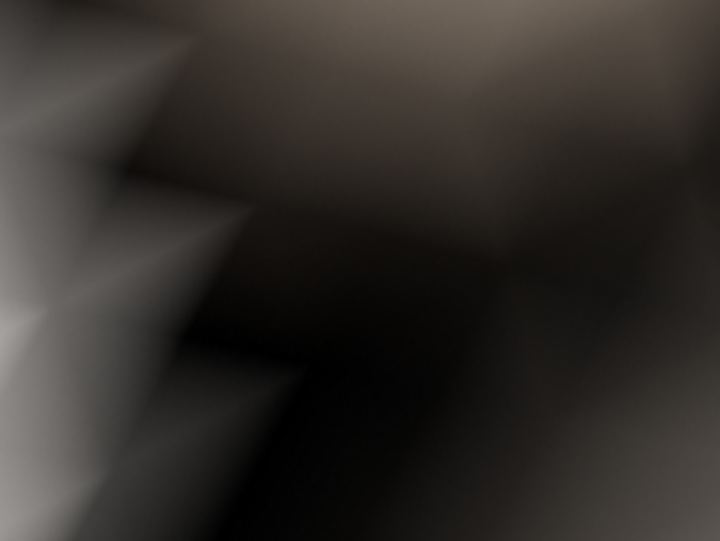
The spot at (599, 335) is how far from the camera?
Roughly 0.378 metres

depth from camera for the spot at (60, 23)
Roughly 0.333 metres

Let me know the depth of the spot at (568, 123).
Roughly 0.368 metres

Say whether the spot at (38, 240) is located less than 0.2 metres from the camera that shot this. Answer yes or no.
No

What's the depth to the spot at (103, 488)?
Roughly 0.351 metres

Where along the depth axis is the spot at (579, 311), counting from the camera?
Roughly 0.375 metres

